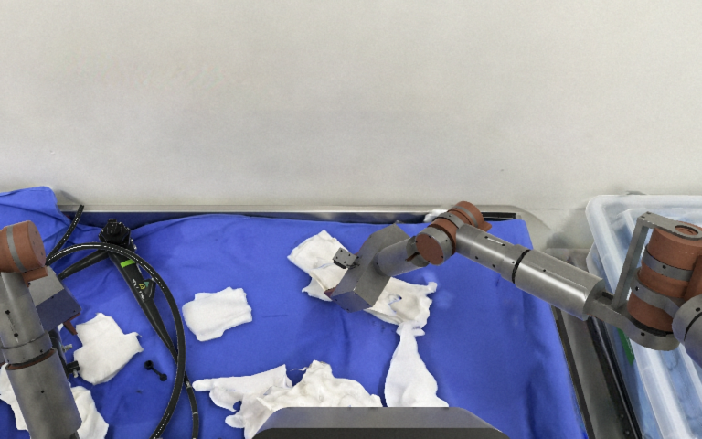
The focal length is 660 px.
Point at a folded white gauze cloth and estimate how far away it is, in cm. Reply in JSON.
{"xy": [200, 312], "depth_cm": 121.5}
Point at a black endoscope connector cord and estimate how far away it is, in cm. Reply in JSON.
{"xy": [74, 248], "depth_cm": 122.9}
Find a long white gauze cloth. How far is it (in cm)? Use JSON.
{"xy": [398, 390], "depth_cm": 109.8}
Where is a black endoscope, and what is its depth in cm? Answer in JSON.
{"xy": [137, 282], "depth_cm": 121.8}
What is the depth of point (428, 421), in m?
0.275
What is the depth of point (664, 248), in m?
0.727
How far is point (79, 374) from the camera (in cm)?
111.6
